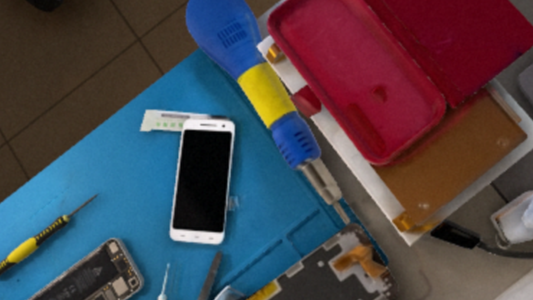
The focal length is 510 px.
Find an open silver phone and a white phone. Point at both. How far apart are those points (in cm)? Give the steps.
Open silver phone: pixel (100, 268), depth ~ 51.8 cm
White phone: pixel (202, 214), depth ~ 51.5 cm
Offset across the image ~ 11.9 cm
Depth offset = 51.8 - 51.5 = 0.3 cm
Distance = sqrt(offset across the image**2 + depth offset**2) = sqrt(11.9**2 + 0.3**2) = 11.9 cm
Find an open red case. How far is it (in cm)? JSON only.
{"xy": [366, 43], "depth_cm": 44.5}
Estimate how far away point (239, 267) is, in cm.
50.5
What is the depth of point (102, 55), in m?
1.393
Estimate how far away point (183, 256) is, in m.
0.517
